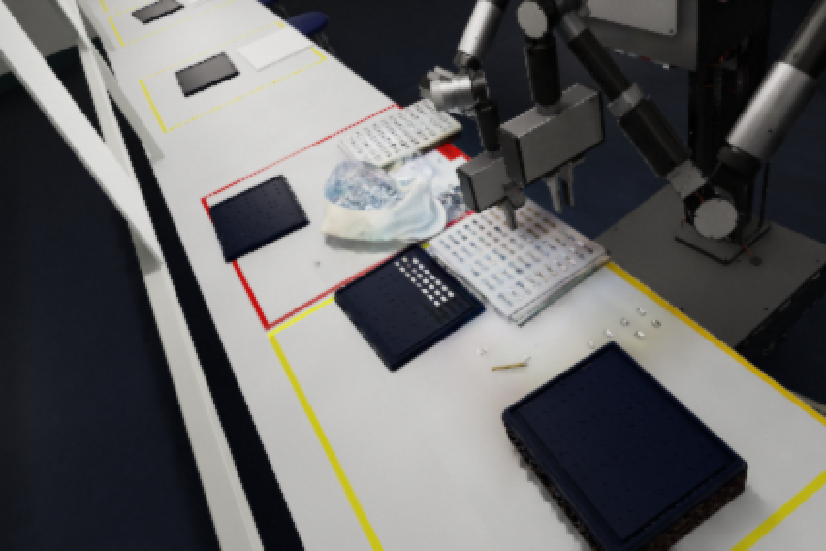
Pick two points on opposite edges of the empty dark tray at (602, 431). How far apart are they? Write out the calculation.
Real span ≈ 25.5 cm
Opposite edges: (568, 368), (683, 517)
Apparent span = √((683 - 568)² + (517 - 368)²) = 188 px
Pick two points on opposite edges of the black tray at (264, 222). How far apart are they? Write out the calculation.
Real span ≈ 20.2 cm
Opposite edges: (217, 235), (297, 197)
Apparent span = √((297 - 217)² + (235 - 197)²) = 89 px
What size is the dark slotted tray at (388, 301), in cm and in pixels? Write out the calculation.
Real span ≈ 20.3 cm
Opposite edges: (360, 334), (451, 274)
Apparent span = √((451 - 360)² + (334 - 274)²) = 109 px
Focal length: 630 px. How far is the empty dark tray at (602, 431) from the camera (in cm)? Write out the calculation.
Depth = focal length · real span / apparent span = 630 · 25.5 / 188 = 85.5 cm
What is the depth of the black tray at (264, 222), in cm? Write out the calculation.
Depth = focal length · real span / apparent span = 630 · 20.2 / 89 = 143.0 cm
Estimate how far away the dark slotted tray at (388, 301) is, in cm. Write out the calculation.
Depth = focal length · real span / apparent span = 630 · 20.3 / 109 = 117.3 cm
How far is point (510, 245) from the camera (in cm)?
120.9
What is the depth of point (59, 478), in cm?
204.8
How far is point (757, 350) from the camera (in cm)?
150.1
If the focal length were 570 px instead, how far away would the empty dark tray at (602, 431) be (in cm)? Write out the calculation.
Depth = focal length · real span / apparent span = 570 · 25.5 / 188 = 77.3 cm
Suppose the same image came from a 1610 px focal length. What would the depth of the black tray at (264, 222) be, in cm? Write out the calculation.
Depth = focal length · real span / apparent span = 1610 · 20.2 / 89 = 365.4 cm
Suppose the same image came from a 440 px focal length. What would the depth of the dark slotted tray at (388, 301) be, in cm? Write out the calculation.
Depth = focal length · real span / apparent span = 440 · 20.3 / 109 = 81.9 cm
